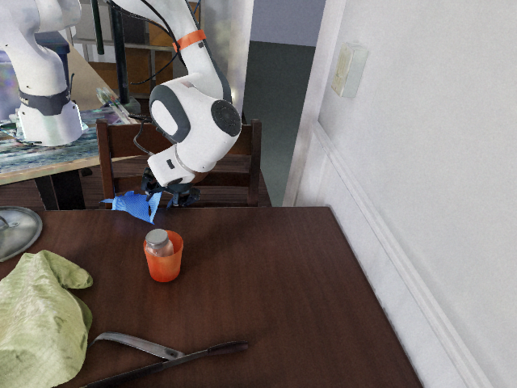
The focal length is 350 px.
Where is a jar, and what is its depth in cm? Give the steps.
Location: (164, 252)
Edge pixels: (147, 252), (172, 247)
Size in pixels = sqrt((172 - 147)^2 + (252 - 247)^2) = 25 px
True size: about 4.8 cm
Depth = focal length * true size / size in pixels = 350 * 4.8 / 25 = 67.2 cm
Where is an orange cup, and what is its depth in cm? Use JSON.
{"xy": [160, 264], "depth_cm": 69.4}
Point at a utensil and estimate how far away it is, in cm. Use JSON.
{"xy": [145, 344], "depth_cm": 61.8}
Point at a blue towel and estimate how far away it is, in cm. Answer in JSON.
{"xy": [119, 203], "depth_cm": 86.2}
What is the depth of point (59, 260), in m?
0.69
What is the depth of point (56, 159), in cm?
99.7
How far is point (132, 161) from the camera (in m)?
2.42
